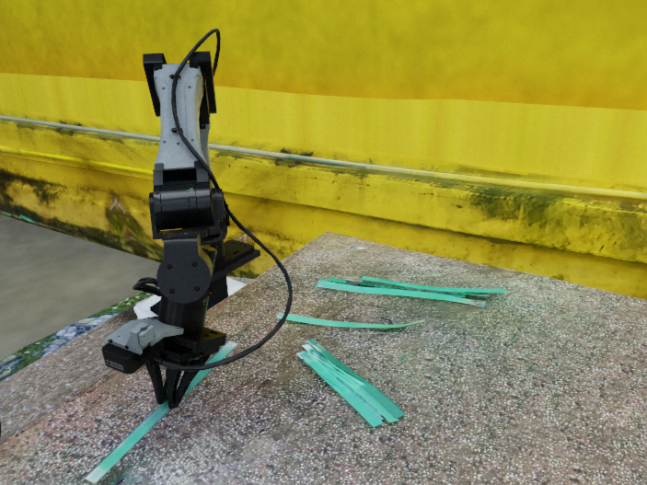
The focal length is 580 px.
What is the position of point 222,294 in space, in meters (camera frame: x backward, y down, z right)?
(-1.160, 0.103, -0.203)

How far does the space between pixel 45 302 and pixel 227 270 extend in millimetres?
1629

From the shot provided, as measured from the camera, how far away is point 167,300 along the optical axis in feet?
2.280

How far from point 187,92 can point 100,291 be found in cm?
193.7

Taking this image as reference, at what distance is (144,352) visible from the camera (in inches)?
25.31

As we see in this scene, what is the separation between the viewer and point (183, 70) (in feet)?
2.568

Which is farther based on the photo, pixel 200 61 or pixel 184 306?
pixel 200 61

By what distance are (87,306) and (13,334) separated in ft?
0.957

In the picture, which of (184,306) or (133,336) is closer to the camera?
(133,336)

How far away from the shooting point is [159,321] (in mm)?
698

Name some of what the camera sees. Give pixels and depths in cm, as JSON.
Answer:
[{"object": "single green strip", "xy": [305, 319], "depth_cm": 96.9}, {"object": "green strips", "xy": [365, 386], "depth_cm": 80.3}, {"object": "teal green strip", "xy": [143, 428], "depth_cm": 69.4}]

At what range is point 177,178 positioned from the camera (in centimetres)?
71.3

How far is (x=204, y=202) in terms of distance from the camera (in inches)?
26.85

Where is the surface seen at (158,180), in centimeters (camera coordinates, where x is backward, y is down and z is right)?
(-68.8, -7.3, -19.6)

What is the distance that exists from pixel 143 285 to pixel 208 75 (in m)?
0.316

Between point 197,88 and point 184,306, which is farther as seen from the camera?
point 197,88

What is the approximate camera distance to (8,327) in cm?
223.5

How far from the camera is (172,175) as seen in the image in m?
0.707
